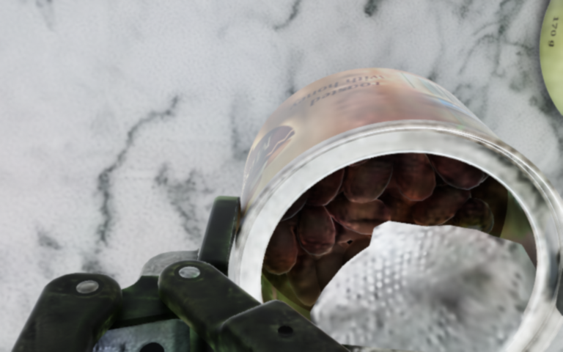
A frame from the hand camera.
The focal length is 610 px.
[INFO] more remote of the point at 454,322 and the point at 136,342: the point at 454,322
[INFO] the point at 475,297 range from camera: 7in
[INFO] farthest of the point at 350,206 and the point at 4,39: the point at 4,39
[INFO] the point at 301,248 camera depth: 7in
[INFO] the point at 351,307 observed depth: 7in
